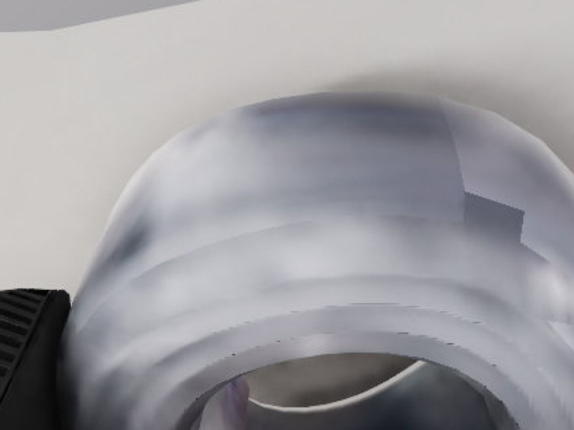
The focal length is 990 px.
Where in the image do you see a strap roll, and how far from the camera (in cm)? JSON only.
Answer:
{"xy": [256, 238], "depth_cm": 13.0}

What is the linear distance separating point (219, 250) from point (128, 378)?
0.02 meters

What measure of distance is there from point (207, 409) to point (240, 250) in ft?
0.13

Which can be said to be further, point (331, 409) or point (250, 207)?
point (331, 409)

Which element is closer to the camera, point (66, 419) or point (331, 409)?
point (66, 419)

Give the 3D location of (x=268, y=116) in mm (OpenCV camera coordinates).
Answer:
(-3, -14, 143)

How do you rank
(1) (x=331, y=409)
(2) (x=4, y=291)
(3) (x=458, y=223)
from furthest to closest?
(1) (x=331, y=409), (2) (x=4, y=291), (3) (x=458, y=223)

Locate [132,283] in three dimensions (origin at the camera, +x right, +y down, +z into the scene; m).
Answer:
(-0.021, 0.010, 0.137)

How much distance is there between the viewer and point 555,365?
5.03 inches

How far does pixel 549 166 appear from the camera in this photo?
0.456ft

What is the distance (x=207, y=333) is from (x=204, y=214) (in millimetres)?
16

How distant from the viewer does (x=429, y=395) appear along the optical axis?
165mm

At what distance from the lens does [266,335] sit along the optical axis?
0.13 m

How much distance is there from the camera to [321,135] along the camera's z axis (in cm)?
13.6

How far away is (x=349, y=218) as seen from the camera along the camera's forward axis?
0.417 ft

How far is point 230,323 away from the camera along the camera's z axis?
0.436 ft

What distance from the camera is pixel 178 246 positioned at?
13.4cm

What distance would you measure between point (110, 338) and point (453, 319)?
0.05 m
